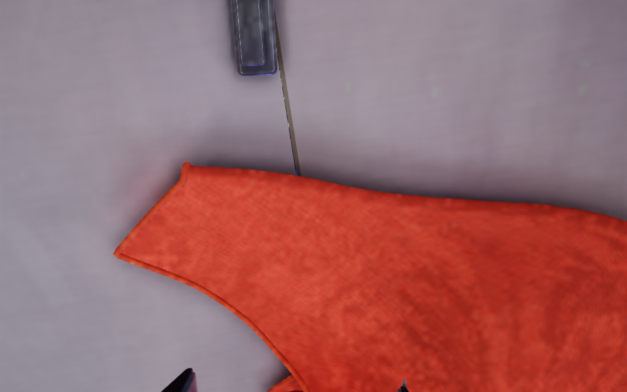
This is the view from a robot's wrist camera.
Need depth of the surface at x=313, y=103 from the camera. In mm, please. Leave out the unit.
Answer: 187
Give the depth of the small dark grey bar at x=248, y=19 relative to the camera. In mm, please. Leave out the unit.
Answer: 166
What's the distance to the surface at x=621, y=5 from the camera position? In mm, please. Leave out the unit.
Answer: 182
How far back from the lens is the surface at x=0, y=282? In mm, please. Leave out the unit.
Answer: 205
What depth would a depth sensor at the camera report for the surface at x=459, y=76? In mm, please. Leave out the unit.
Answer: 187
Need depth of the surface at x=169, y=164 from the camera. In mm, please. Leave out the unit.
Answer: 192
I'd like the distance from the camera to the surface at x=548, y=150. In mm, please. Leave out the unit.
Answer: 201
